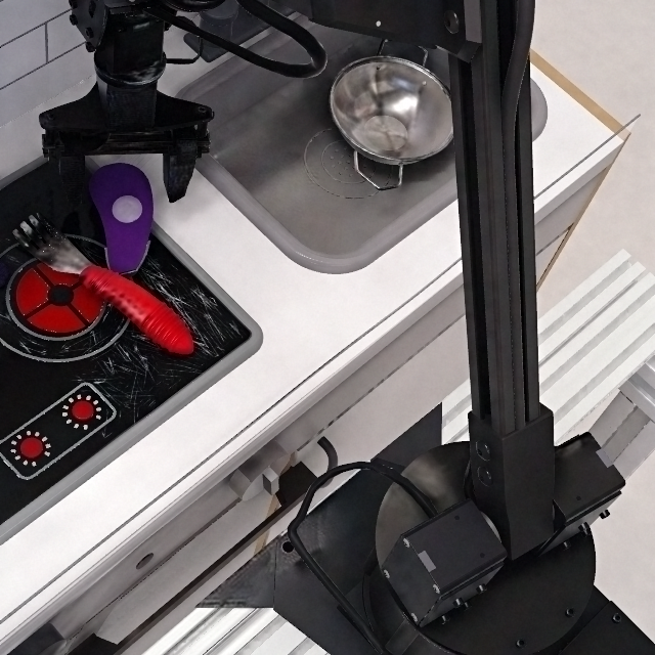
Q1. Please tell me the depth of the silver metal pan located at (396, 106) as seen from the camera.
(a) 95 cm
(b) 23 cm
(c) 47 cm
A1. (a)

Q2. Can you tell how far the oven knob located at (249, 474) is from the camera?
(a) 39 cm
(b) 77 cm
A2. (b)

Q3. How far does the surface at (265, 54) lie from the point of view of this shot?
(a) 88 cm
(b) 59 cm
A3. (a)

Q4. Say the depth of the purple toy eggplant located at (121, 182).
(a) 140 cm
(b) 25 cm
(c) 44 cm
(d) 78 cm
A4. (d)

